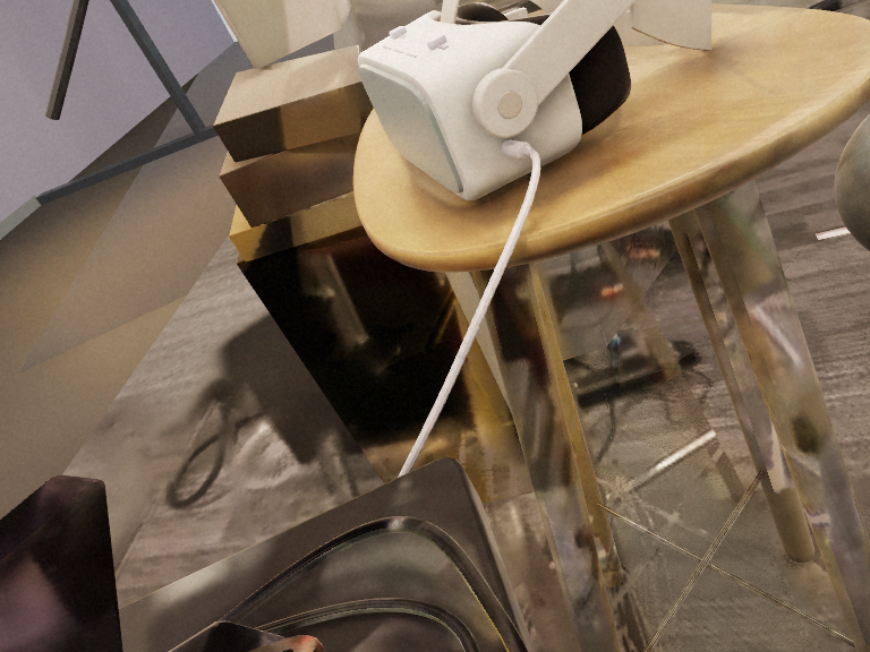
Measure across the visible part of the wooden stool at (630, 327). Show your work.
Actual size: about 20.4 cm
Edges: (487, 327), (801, 327)
Size in pixels = 801 - 487 = 314 px
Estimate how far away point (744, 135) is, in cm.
30.2
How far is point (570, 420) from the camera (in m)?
0.759
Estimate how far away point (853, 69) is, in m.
0.314
